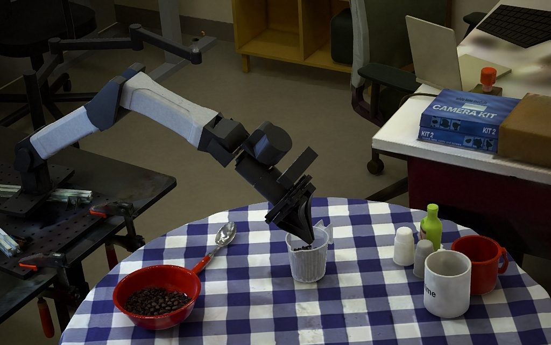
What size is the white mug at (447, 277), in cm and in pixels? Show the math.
Actual span ≈ 12.4 cm
Edge pixels: (446, 317), (448, 250)
Apparent span = √((448 - 446)² + (317 - 250)²) = 67 px
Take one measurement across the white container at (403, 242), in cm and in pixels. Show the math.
Actual span ≈ 7.8 cm
Edge pixels: (403, 227), (403, 266)
Apparent span = 266 - 227 = 39 px
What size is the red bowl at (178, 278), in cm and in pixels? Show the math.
Actual span ≈ 15.9 cm
Edge pixels: (112, 297), (197, 297)
Apparent span = 197 - 112 = 85 px
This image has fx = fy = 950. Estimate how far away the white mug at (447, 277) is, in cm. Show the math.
Distance = focal length · actual span / apparent span = 950 · 12.4 / 67 = 175.8 cm
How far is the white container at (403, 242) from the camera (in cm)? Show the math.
Distance = focal length · actual span / apparent span = 950 · 7.8 / 39 = 190.0 cm
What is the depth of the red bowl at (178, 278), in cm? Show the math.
Distance = focal length · actual span / apparent span = 950 · 15.9 / 85 = 177.7 cm
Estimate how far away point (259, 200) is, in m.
3.512
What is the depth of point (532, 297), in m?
1.765
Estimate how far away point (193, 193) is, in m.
3.581
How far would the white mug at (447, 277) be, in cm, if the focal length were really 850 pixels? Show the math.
Distance = focal length · actual span / apparent span = 850 · 12.4 / 67 = 157.3 cm
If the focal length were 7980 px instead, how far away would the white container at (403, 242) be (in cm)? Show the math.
Distance = focal length · actual span / apparent span = 7980 · 7.8 / 39 = 1596.0 cm
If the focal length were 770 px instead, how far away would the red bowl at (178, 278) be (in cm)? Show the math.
Distance = focal length · actual span / apparent span = 770 · 15.9 / 85 = 144.0 cm
